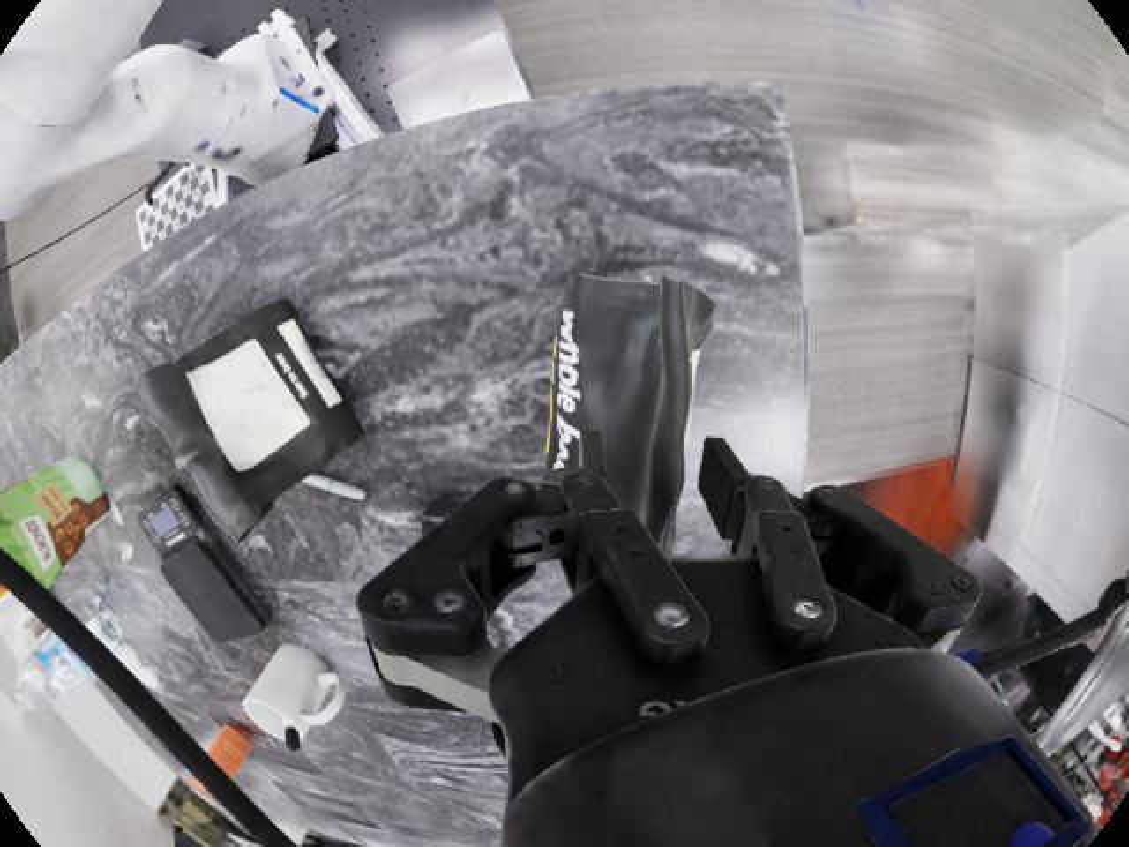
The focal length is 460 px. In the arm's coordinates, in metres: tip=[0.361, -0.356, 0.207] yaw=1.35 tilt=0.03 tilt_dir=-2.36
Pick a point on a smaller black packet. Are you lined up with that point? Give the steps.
Smaller black packet: pixel (240, 410)
Spot straight below the gripper: (620, 361)
Error right in the picture ≈ -0.247 m
Error up in the picture ≈ -0.018 m
Picture right, in the arm's axes = (cos(yaw), sin(yaw)) = (cos(1.35), sin(1.35)) = (0.219, 0.976)
Picture up, in the arm's axes = (-sin(yaw), cos(yaw)) = (-0.976, 0.219)
Move = error right * picture right + error up * picture up = -0.247 * (0.219, 0.976) + (-0.018) * (-0.976, 0.219) = (-0.037, -0.245) m
New position = tip + move = (0.361, -0.356) + (-0.037, -0.245) = (0.324, -0.601) m
Length of the move = sqrt((-0.037)^2 + (-0.245)^2) = 0.248 m
Lined up (within 0.02 m)? 0.248 >= 0.02, so no
